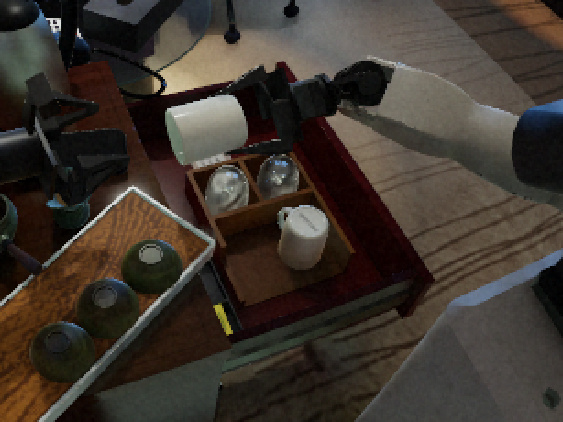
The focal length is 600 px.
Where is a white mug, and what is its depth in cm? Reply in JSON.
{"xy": [228, 127], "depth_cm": 76.4}
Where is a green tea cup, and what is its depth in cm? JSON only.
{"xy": [118, 310], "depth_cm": 68.8}
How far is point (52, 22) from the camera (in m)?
1.212
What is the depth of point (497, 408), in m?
0.225
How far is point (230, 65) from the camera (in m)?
2.456
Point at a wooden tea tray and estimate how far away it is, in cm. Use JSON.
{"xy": [10, 410], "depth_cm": 61.1}
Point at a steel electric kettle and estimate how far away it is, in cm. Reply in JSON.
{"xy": [4, 46], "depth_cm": 82.3}
